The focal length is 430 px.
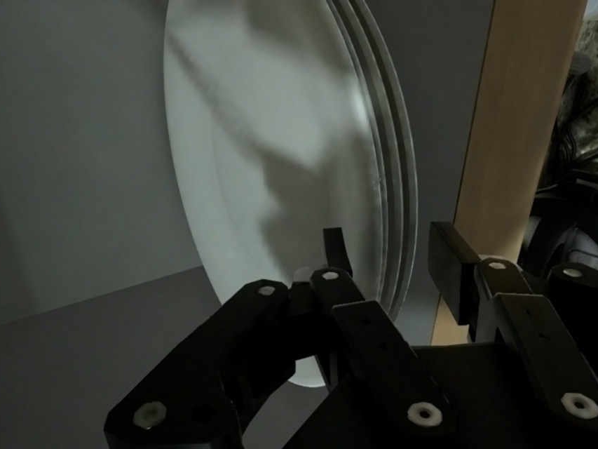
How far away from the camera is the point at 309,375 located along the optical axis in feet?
0.812

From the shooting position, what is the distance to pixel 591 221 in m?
0.543

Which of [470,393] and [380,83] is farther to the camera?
[380,83]

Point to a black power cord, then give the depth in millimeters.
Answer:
(571, 161), 758 millimeters

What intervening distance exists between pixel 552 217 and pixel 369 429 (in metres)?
0.599

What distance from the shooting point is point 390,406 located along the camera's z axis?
0.236ft

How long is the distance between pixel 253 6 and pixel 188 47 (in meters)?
0.097

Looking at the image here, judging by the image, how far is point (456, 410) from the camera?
7.8 centimetres

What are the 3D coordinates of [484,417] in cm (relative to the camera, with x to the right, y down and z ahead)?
(3.3, 3.4, 7.7)

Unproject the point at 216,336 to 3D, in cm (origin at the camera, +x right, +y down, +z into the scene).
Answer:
(-1.9, 2.6, 10.0)

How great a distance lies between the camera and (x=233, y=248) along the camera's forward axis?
346 millimetres

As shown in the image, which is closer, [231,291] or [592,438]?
[592,438]

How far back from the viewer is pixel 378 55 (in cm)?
17.6

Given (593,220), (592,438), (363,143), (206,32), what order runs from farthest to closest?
1. (593,220)
2. (206,32)
3. (363,143)
4. (592,438)

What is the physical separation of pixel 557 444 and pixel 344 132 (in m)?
0.129

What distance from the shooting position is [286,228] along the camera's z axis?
0.875 ft

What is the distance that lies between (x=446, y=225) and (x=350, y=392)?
92mm

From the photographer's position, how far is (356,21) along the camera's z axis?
0.561 feet
